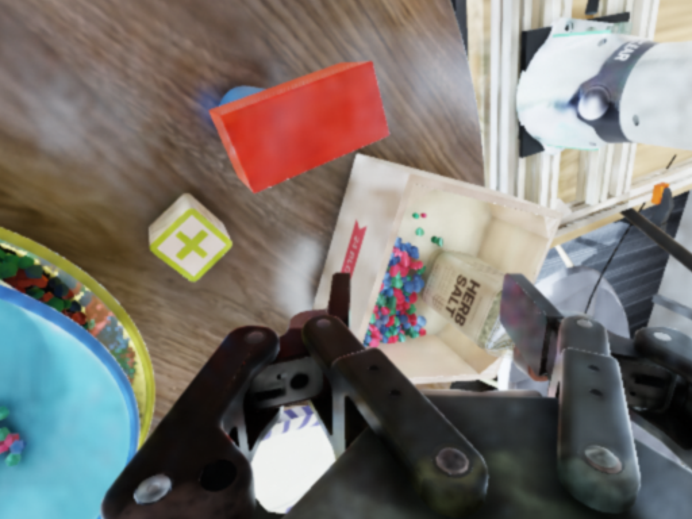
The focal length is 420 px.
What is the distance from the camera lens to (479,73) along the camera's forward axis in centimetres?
58.0

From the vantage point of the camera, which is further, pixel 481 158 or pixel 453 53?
pixel 481 158

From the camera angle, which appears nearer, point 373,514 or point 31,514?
point 373,514

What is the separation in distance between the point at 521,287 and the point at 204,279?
181mm

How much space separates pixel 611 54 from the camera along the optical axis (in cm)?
46.3

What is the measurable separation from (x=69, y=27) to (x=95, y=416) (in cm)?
17.1

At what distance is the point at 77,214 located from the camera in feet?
0.694

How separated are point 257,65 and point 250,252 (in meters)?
0.107

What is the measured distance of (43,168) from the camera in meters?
0.198

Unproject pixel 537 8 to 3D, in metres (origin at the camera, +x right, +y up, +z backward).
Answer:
(0.266, 0.349, -0.556)

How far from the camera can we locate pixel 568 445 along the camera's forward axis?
73mm

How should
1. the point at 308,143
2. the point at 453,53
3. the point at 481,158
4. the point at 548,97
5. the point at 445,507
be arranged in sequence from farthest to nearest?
the point at 548,97 > the point at 481,158 > the point at 453,53 > the point at 308,143 > the point at 445,507

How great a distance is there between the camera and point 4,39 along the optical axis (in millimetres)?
175

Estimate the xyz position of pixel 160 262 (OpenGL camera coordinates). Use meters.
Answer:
(-0.105, -0.002, -0.238)

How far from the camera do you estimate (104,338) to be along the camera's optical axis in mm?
208

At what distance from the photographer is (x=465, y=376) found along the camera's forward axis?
0.295 meters

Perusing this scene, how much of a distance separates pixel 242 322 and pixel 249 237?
0.194 ft
